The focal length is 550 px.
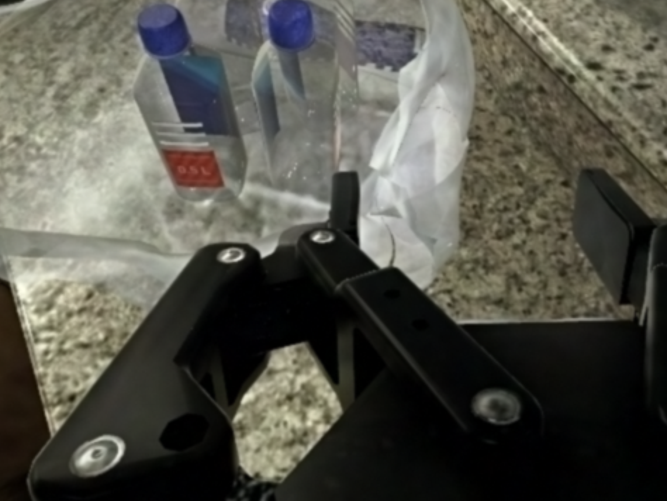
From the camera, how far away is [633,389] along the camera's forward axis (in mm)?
80

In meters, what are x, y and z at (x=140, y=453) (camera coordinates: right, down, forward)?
(-0.023, 0.024, 0.074)

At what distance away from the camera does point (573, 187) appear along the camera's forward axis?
500 millimetres

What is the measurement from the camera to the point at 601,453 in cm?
7.1

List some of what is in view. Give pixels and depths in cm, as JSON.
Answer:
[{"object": "empty water bottle", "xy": [185, 106], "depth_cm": 38.5}]

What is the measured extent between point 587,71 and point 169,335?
1.383ft

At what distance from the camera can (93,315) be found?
0.468 metres

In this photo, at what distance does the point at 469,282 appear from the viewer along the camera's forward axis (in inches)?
18.37

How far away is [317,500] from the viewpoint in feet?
0.229

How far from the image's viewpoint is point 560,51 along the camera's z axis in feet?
1.384

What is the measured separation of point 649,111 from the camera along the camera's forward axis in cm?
39.3

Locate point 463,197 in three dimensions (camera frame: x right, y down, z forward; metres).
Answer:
(0.122, -0.053, 0.500)
